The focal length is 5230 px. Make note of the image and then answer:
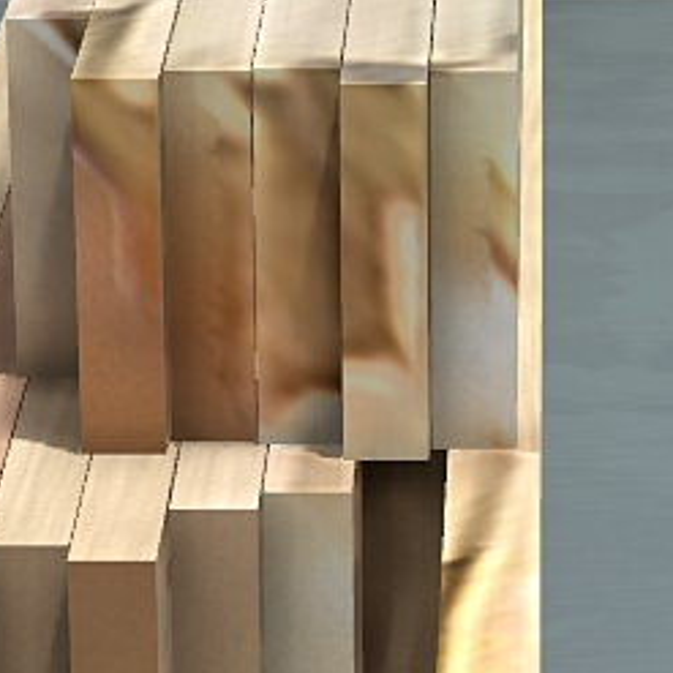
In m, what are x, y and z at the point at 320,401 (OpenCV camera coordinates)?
(-0.003, 0.010, 0.825)

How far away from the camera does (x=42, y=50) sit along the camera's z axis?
84.1 cm

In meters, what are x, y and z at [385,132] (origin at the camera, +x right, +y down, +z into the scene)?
(0.008, -0.031, 0.803)

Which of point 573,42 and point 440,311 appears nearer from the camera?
point 440,311

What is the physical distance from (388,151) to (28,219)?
7.5 centimetres

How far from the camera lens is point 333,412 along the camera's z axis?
826mm

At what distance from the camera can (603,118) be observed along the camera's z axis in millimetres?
1218

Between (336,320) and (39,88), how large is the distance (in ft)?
0.21

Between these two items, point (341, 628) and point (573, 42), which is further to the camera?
point (573, 42)

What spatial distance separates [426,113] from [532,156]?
175 mm

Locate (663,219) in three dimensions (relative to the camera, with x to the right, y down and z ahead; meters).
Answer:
(0.071, -0.026, 1.144)

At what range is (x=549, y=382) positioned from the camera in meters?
1.04

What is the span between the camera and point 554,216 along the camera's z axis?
1147mm

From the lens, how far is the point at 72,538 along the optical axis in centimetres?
79.3

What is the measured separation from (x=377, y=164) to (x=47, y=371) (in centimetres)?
8.3

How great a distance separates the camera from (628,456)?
1.00 metres

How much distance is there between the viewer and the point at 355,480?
0.82 metres

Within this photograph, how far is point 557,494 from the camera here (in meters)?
0.98

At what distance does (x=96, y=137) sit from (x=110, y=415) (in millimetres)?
46

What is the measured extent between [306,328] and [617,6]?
19.77 inches
